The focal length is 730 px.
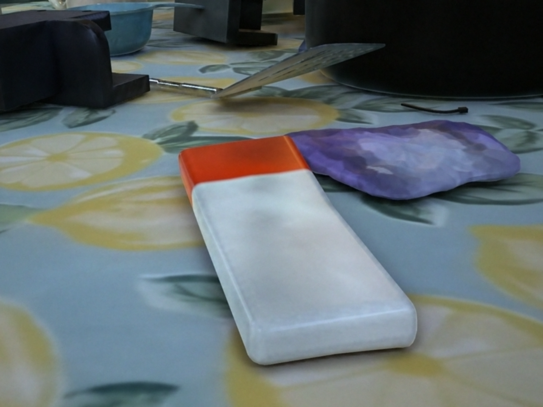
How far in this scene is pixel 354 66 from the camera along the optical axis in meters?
0.384

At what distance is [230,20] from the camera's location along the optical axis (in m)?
0.543

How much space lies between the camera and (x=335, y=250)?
0.172 m

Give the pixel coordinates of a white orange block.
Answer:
[254, 225]

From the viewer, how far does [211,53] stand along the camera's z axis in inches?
21.52

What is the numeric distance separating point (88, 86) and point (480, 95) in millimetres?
198

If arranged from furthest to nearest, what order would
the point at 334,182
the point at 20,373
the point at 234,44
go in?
the point at 234,44 → the point at 334,182 → the point at 20,373

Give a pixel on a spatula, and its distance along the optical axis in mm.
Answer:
[283,68], 328 mm

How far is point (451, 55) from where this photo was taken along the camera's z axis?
353mm

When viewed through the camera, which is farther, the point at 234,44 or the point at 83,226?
the point at 234,44

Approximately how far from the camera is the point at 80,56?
366 mm

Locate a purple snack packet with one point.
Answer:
(395, 172)

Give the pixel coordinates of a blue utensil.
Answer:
(71, 40)

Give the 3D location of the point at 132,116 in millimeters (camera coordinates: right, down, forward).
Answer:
(-68, -43, 359)

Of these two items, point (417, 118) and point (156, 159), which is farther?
point (417, 118)

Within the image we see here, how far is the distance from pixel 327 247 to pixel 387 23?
218mm

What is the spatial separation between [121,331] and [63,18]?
0.835 ft

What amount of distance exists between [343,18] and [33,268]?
0.239 m

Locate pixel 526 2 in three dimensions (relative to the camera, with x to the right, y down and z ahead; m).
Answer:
(0.119, -0.094, 0.342)

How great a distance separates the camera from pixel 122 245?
209 millimetres

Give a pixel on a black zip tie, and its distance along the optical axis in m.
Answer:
(460, 110), 0.344 m

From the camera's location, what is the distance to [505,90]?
14.26 inches
